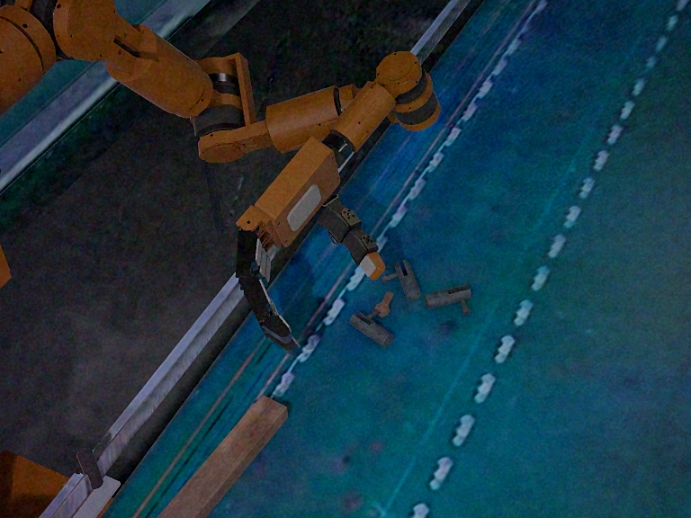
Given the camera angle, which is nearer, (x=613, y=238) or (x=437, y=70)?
(x=613, y=238)

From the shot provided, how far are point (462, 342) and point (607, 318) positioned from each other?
0.698 ft

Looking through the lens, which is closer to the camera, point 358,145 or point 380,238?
point 358,145

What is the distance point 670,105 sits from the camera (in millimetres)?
1851

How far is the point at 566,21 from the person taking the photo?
6.763ft

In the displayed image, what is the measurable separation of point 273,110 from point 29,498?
3.148 feet

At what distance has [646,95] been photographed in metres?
1.876

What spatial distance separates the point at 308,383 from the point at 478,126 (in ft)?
2.072

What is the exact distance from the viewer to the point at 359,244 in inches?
57.78

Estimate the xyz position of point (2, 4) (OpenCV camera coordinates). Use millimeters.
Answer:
(-428, -317, 1297)

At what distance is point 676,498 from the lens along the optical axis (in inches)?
50.79

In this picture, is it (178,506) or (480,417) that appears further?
(480,417)

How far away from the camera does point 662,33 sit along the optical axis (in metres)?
2.013

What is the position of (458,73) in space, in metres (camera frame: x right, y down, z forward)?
(0.211, -0.347, 1.954)

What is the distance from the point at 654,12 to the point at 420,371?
3.362 feet

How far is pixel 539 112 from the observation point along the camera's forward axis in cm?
185.6

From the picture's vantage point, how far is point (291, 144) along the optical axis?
4.982ft
